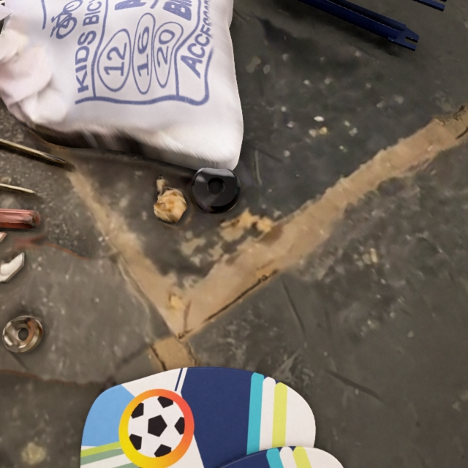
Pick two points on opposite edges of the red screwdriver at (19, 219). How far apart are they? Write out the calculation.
Actual size ≈ 2.2 cm
Endpoints: (19, 228), (20, 209)
Size in the image = sqrt((20 - 19)^2 + (228 - 209)^2) = 19 px
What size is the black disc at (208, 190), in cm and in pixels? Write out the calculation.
Actual size ≈ 6.5 cm
Endpoints: (191, 190), (240, 190)
Size in the image = 240 - 191 = 49 px
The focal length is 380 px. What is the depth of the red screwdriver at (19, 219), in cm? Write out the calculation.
Distance = focal length * actual size / size in the image = 380 * 2.2 / 19 = 44.0 cm
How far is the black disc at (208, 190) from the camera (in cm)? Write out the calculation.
Distance = focal length * actual size / size in the image = 380 * 6.5 / 49 = 50.4 cm
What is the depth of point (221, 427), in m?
0.436
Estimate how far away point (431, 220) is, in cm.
52.7
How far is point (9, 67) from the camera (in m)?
0.474
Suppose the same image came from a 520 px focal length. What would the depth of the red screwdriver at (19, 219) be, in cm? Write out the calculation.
Distance = focal length * actual size / size in the image = 520 * 2.2 / 19 = 60.2 cm
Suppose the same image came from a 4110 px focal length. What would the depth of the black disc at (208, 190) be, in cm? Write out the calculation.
Distance = focal length * actual size / size in the image = 4110 * 6.5 / 49 = 545.2 cm
